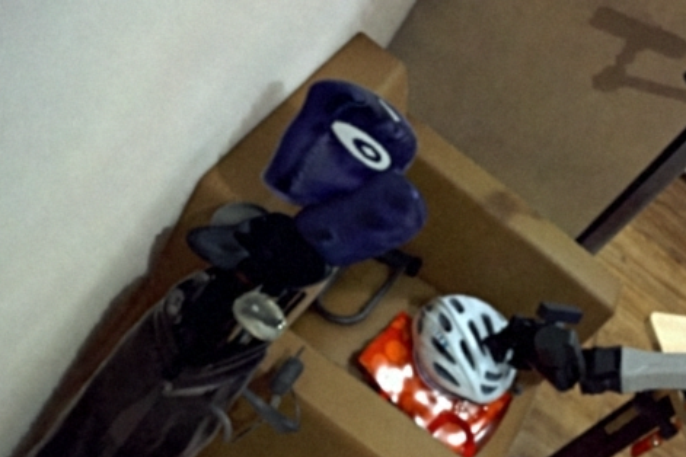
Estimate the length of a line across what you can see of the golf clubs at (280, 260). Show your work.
Real size ≈ 43.4 cm
Endpoints: (211, 343), (401, 115)
Size in the image = √((401 - 211)² + (343 - 115)²) = 297 px
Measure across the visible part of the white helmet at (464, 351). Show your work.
Real size ≈ 22.5 cm
Endpoints: (451, 295), (477, 404)
Size in the image = √((477 - 451)² + (404 - 295)²) = 112 px
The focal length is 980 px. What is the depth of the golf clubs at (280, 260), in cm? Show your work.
Depth = focal length · real size / size in the image = 980 · 43.4 / 297 = 143.2 cm
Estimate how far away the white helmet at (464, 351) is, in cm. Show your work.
Depth = focal length · real size / size in the image = 980 · 22.5 / 112 = 196.9 cm
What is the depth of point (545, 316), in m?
1.730
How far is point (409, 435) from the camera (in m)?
1.556
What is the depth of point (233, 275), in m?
1.478
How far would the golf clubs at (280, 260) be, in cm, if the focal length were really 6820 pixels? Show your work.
Depth = focal length · real size / size in the image = 6820 · 43.4 / 297 = 996.6 cm
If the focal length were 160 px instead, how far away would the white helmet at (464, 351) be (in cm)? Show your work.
Depth = focal length · real size / size in the image = 160 · 22.5 / 112 = 32.1 cm
